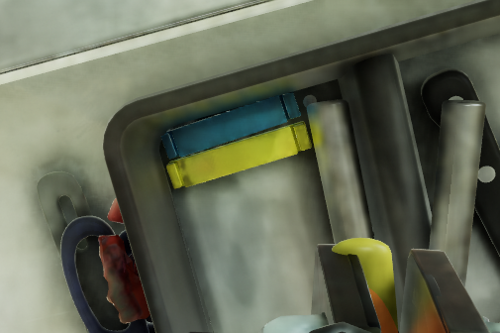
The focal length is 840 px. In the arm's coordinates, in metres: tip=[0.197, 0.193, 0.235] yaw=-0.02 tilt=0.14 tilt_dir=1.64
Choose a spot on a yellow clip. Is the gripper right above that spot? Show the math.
Yellow clip: pixel (270, 146)
Spot straight below the gripper: (304, 146)
Error right in the picture ≈ -0.015 m
Error up in the picture ≈ 0.000 m
Picture right, in the arm's axes = (cos(yaw), sin(yaw)) = (cos(-0.02), sin(-0.02)) = (1.000, -0.020)
Picture up, in the arm's axes = (-sin(yaw), cos(yaw)) = (0.020, 1.000)
Move = error right * picture right + error up * picture up = -0.015 * (1.000, -0.020) + 0.000 * (0.020, 1.000) = (-0.015, 0.000) m
Target = tip + move = (0.197, 0.193) + (-0.015, 0.000) = (0.182, 0.193) m
Distance to move = sqrt((-0.015)^2 + 0.000^2) = 0.015 m
Lined up (within 0.02 m)? 0.015 < 0.02, so yes
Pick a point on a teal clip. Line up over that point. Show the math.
Teal clip: pixel (179, 139)
Spot straight below the gripper: (304, 146)
Error right in the picture ≈ -0.055 m
Error up in the picture ≈ 0.001 m
Picture right, in the arm's axes = (cos(yaw), sin(yaw)) = (cos(-0.02), sin(-0.02)) = (1.000, -0.020)
Picture up, in the arm's axes = (-sin(yaw), cos(yaw)) = (0.020, 1.000)
Move = error right * picture right + error up * picture up = -0.055 * (1.000, -0.020) + 0.001 * (0.020, 1.000) = (-0.055, 0.002) m
Target = tip + move = (0.197, 0.193) + (-0.055, 0.002) = (0.142, 0.195) m
Distance to move = sqrt((-0.055)^2 + 0.002^2) = 0.055 m
Already lined up (within 0.02 m)? 0.055 >= 0.02, so no
